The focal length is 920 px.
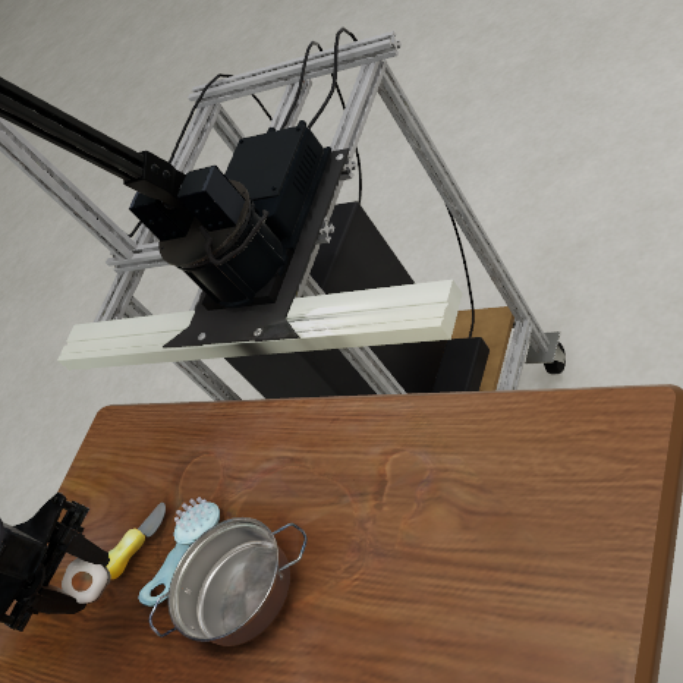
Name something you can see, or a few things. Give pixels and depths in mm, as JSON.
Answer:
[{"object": "black white cylinder", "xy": [85, 585], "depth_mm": 704}, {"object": "silver pot", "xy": [241, 562], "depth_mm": 743}, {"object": "yellow knife", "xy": [119, 556], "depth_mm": 801}]

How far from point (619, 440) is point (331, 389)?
1.919ft

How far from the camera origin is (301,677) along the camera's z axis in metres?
0.65

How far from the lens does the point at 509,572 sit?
61.5 centimetres

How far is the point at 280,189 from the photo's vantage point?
900 millimetres

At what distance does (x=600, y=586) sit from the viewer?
1.886 ft

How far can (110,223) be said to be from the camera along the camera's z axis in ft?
3.44

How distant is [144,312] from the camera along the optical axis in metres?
1.11

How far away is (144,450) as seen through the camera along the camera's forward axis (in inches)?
35.34

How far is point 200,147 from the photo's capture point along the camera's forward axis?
47.57 inches

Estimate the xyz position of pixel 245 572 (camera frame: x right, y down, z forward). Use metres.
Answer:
(-0.077, 0.185, 0.734)

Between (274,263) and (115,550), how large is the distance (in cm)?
30.1

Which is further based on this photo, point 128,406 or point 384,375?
point 384,375

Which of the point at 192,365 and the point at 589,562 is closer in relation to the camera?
the point at 589,562

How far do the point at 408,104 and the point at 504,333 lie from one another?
407mm

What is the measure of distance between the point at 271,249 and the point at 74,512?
31.2 cm

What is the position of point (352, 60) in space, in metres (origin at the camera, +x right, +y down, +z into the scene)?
(0.014, -0.326, 1.092)

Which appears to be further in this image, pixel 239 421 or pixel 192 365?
pixel 192 365
